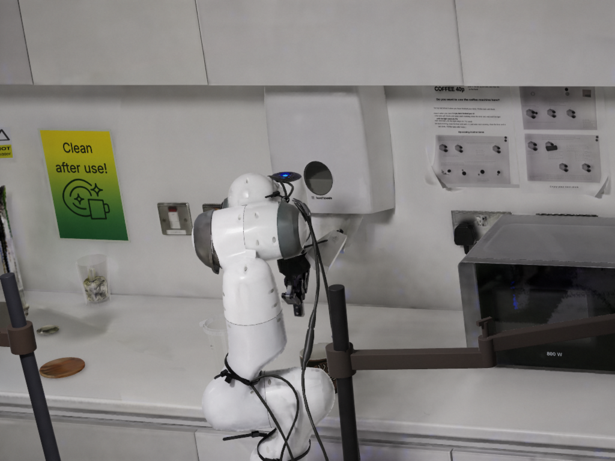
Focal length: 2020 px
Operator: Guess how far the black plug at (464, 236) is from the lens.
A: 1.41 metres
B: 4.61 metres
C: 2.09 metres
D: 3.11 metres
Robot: B
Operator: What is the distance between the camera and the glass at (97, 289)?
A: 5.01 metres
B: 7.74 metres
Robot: A
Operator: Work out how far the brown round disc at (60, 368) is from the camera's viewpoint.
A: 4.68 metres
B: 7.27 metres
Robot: A
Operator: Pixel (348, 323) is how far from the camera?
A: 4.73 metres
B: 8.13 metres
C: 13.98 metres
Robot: A
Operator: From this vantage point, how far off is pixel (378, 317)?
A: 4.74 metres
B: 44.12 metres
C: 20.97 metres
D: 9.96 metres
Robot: A
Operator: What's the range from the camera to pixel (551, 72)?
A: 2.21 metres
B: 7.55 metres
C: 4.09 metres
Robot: C
